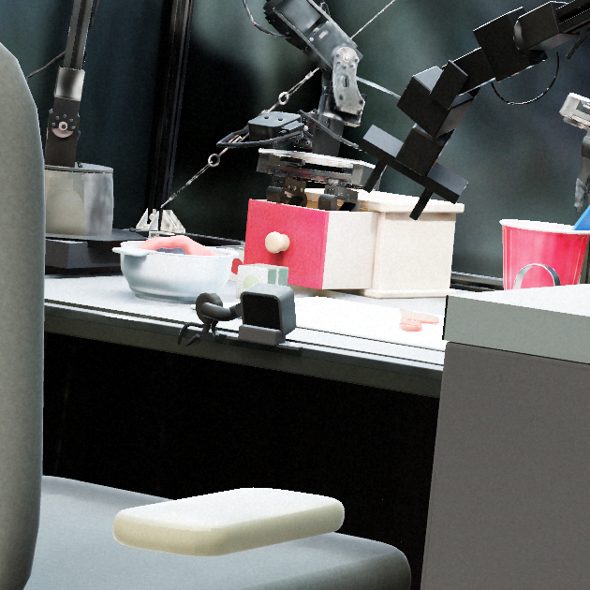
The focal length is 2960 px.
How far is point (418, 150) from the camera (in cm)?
258.9
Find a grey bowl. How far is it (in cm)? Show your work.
Location: (182, 282)
Opposite edges: (120, 268), (228, 278)
Size in pixels = √((228 - 120)² + (278 - 268)²) = 108 px
Physical size ≈ 11.2 cm
Depth = focal length · physical size / size in pixels = 2960 · 11.2 / 108 = 307.0 cm
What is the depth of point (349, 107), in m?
3.313
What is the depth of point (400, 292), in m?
3.343
